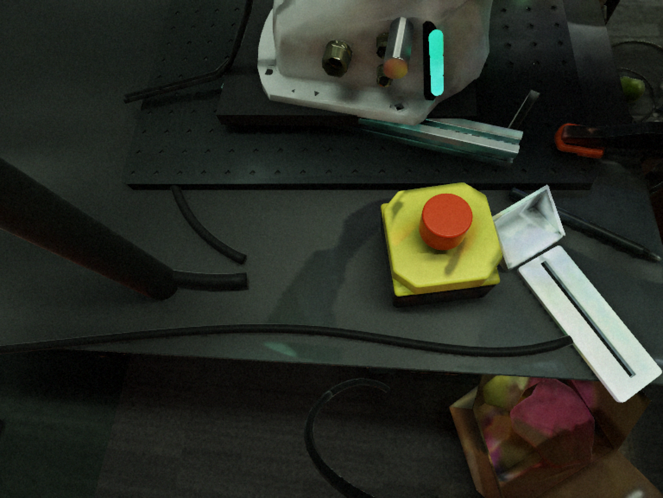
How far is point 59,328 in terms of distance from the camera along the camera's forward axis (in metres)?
0.365

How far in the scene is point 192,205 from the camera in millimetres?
398

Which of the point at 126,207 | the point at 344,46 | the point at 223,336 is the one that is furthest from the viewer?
the point at 126,207

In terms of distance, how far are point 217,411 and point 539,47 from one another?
3.290ft

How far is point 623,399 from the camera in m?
0.290

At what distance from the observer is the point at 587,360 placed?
0.993 feet

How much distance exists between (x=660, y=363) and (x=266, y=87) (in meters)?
0.403

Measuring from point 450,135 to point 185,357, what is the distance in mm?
962

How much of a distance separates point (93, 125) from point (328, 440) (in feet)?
2.733

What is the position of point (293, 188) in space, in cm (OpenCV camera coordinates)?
(-3.8, -5.9, 38.9)

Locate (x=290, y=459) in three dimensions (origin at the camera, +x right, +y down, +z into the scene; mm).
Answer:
(-99, 506, 955)

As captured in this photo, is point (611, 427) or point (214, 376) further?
point (214, 376)

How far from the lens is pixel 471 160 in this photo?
0.367 m

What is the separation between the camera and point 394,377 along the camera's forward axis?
996 millimetres

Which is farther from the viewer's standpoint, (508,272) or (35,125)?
(35,125)

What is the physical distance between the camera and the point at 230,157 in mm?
398

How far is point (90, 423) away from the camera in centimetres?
104.1
